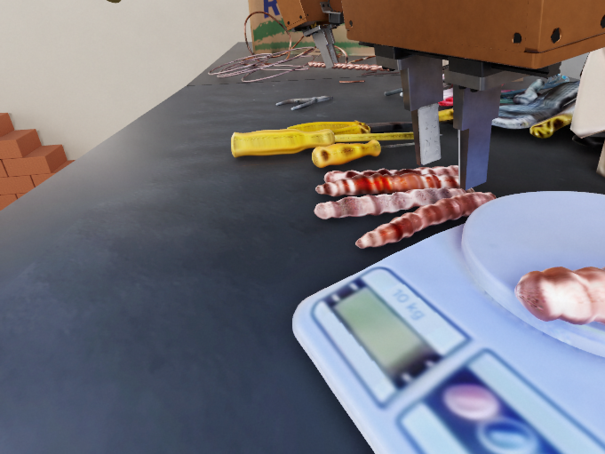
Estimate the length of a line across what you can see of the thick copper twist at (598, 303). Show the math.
Physical size ≈ 2.0 cm
Edge pixels: (597, 268), (600, 324)
Size in pixels = √((600 − 597)² + (324 − 268)²) = 56 px
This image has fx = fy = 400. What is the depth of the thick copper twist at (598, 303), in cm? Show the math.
Distance = focal length × physical size / size in pixels = 400 × 2.0 / 56 = 14.3 cm
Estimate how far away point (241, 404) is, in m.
0.171
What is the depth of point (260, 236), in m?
0.294
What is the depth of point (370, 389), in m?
0.157
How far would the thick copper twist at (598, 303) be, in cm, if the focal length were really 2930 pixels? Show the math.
Distance = focal length × physical size / size in pixels = 2930 × 2.0 / 56 = 104.6 cm
